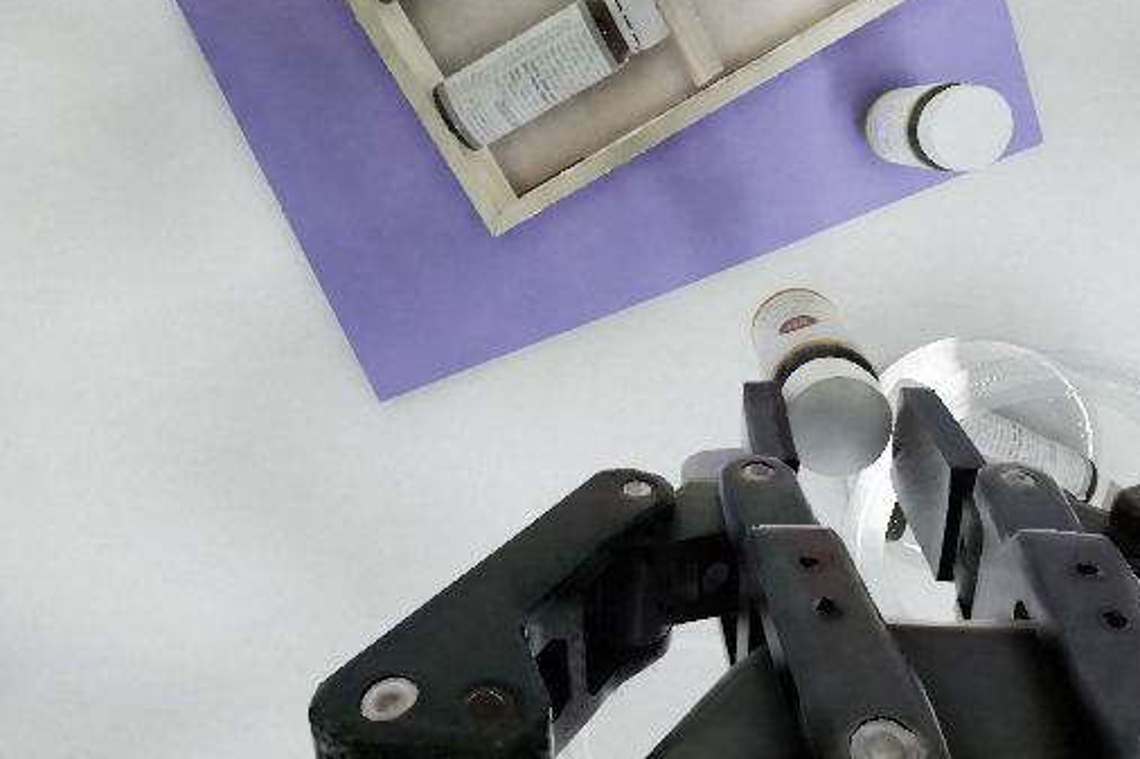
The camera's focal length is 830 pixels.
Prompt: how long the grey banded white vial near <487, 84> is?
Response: around 63 mm

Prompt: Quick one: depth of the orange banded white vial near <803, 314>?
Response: around 201 mm

